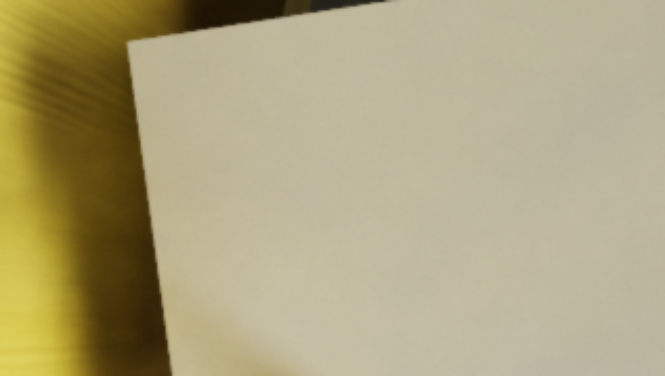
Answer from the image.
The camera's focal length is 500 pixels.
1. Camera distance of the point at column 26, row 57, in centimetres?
~23.7 cm.
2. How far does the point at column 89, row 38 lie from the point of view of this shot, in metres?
~0.269 m.
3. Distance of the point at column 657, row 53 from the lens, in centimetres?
~9.0 cm.
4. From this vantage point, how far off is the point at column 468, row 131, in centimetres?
~10.7 cm.
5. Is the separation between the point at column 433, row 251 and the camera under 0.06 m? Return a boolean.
False
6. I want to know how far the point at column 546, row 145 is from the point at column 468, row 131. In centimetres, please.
~1.5 cm.
